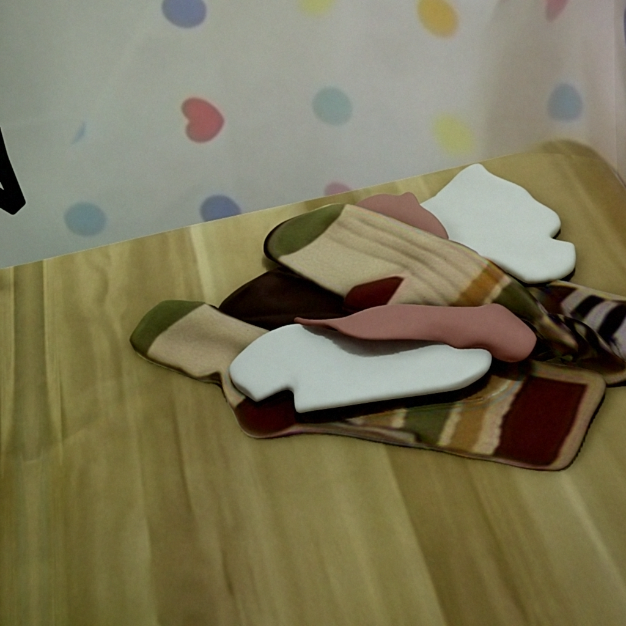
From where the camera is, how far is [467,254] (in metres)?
0.970

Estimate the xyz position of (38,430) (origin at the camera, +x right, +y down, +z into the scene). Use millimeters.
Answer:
(-165, 71, 953)

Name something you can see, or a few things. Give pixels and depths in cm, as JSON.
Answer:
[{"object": "pink ankle sock", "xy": [403, 321], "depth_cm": 92.0}, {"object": "white ankle sock", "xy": [315, 357], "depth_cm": 93.3}]

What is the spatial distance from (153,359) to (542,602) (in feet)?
1.077

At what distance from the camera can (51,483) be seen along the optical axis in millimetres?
907

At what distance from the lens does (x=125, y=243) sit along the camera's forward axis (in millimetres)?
1127

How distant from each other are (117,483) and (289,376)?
11.8cm

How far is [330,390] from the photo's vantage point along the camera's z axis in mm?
905

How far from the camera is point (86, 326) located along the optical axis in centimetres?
104.2

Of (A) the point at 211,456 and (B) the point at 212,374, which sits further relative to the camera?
(B) the point at 212,374

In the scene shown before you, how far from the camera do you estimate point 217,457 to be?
90.4cm

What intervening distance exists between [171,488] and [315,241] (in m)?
0.238

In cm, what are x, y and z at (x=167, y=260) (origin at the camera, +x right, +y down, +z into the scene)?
(-10.1, -3.7, 109.9)

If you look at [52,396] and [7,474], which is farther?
[52,396]

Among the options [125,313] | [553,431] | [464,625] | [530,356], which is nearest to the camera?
[464,625]

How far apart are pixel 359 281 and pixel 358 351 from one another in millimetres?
86

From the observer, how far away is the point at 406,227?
1.026m

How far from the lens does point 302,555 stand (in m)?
0.823
